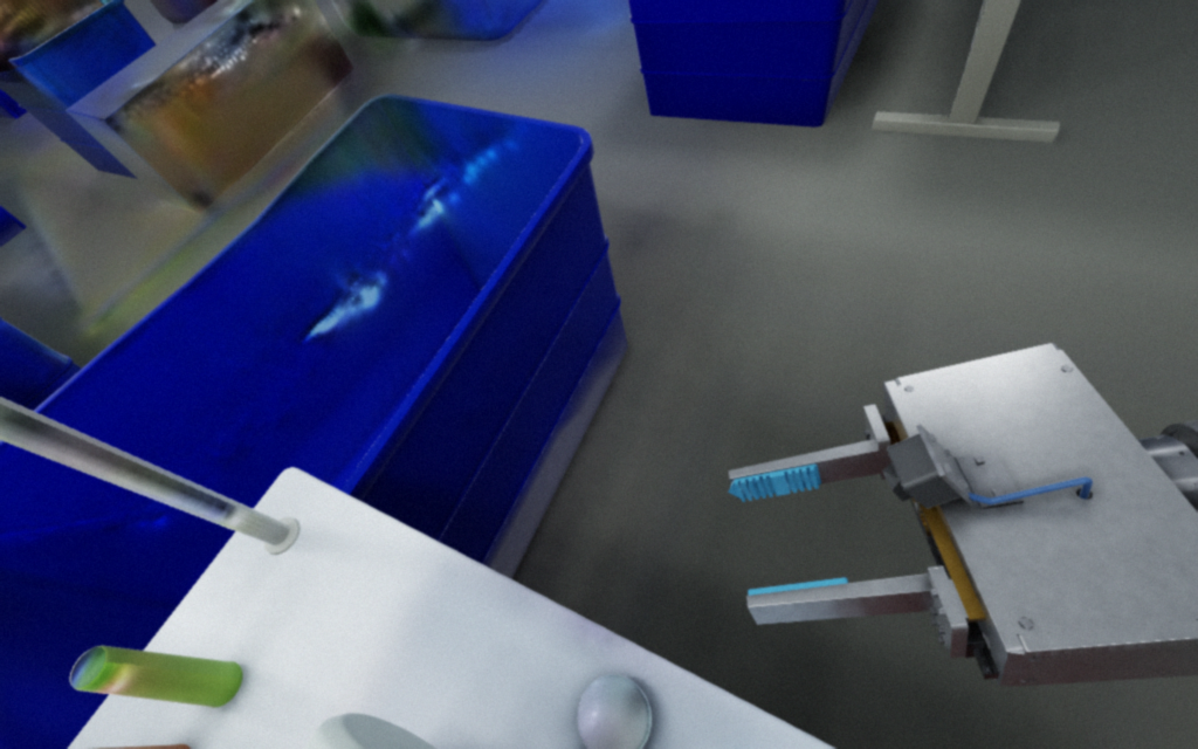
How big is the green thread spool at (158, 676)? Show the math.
Real size ≈ 10.9 cm
Opposite edges: (73, 666), (240, 686)
Size in pixels = √((240 - 73)² + (686 - 666)²) = 168 px
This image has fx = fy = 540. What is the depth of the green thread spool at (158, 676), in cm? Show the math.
Depth = focal length · real size / size in pixels = 540 · 10.9 / 168 = 35.0 cm
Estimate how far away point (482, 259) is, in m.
1.506
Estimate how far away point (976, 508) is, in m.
0.239
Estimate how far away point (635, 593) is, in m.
1.076
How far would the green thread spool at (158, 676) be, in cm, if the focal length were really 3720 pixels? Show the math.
Depth = focal length · real size / size in pixels = 3720 · 10.9 / 168 = 241.4 cm
